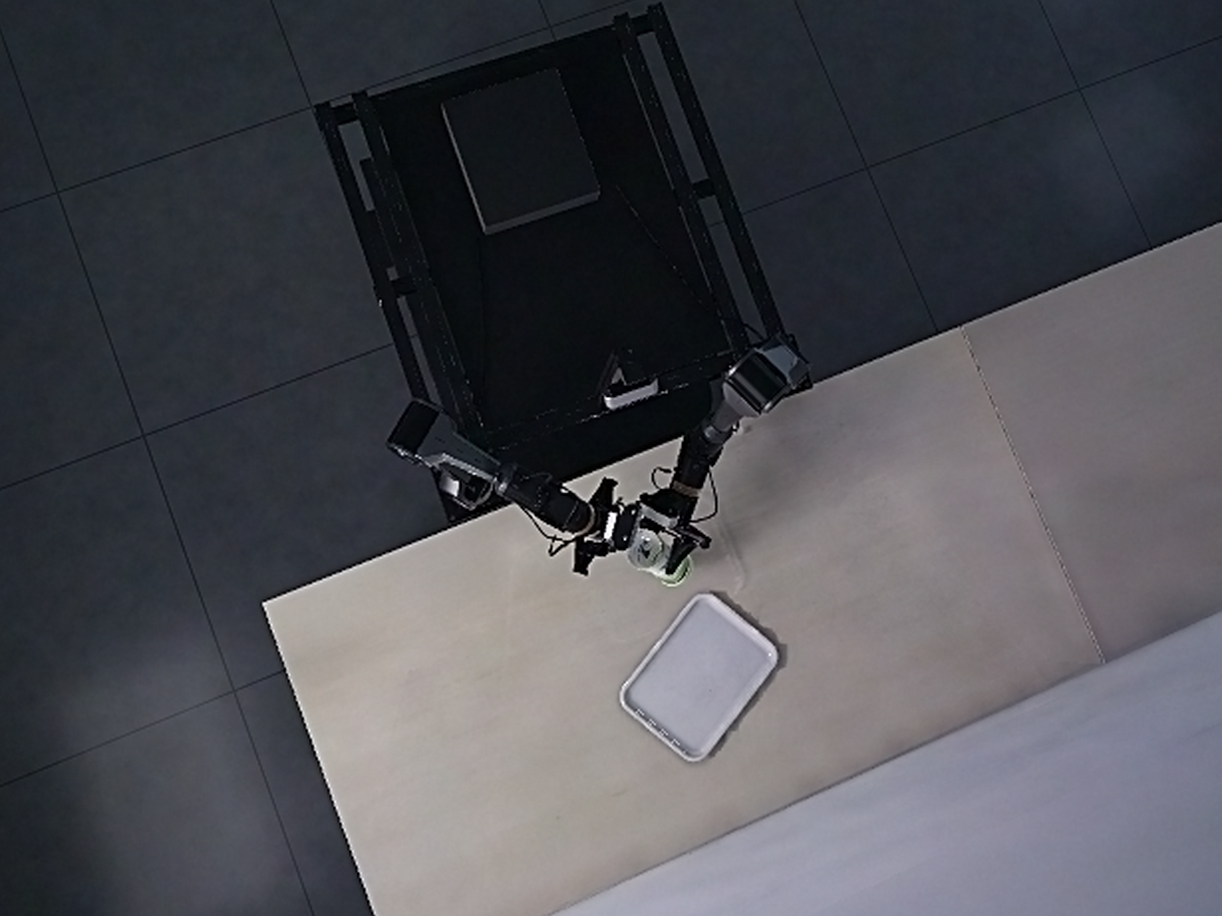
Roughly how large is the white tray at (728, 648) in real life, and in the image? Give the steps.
Actual size ≈ 25.9 cm
Opposite edges: (655, 733), (744, 620)
Apparent size = √((744 − 655)² + (733 − 620)²) = 144 px
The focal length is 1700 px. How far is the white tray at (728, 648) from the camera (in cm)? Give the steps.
Distance = focal length × actual size / apparent size = 1700 × 25.9 / 144 = 305.8 cm
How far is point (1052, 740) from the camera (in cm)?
270.3
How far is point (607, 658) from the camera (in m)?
3.111
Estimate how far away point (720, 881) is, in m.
2.673
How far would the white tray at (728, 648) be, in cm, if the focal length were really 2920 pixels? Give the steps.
Distance = focal length × actual size / apparent size = 2920 × 25.9 / 144 = 525.2 cm
